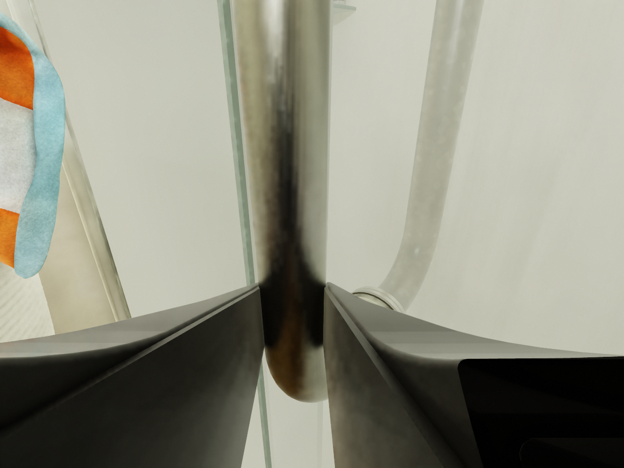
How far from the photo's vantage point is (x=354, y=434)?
41mm

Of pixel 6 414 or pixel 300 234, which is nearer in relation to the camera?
pixel 6 414

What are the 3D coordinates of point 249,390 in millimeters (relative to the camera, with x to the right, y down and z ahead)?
(-15, 37, 76)

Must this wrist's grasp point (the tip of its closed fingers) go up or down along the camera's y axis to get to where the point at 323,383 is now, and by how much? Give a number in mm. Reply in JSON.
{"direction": "down", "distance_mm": 29}

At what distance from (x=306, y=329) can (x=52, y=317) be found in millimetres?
988

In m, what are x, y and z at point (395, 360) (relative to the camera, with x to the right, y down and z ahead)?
(0.007, 0.010, 0.025)

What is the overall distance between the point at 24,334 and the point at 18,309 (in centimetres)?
2.9

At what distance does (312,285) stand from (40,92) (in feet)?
1.19

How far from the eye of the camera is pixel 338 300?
6.2cm

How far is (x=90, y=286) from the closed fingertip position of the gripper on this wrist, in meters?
0.95

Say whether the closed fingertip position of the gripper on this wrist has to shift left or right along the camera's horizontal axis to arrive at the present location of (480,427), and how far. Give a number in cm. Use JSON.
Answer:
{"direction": "right", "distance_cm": 1.8}

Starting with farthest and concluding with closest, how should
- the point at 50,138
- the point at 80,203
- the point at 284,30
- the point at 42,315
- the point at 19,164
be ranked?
1. the point at 80,203
2. the point at 42,315
3. the point at 50,138
4. the point at 19,164
5. the point at 284,30

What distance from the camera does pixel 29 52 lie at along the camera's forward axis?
0.29 meters

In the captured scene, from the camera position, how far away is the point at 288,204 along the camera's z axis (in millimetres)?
69

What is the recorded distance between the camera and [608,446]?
0.052 feet

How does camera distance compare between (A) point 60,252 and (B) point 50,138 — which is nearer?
(B) point 50,138

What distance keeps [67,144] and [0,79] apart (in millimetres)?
501

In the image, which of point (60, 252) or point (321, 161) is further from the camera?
point (60, 252)

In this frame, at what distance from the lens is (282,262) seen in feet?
0.25

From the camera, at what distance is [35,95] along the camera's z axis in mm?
298

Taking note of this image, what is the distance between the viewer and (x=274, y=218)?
0.231 feet

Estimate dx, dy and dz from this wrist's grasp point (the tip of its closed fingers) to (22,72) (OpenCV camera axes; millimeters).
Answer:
(-256, -165, 190)

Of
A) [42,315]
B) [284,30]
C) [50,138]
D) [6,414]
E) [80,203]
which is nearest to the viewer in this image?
[6,414]

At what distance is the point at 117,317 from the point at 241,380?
1.01 metres

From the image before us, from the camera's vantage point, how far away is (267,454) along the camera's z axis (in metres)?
0.27

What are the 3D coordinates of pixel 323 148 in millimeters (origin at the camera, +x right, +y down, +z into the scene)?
(3, -18, 68)
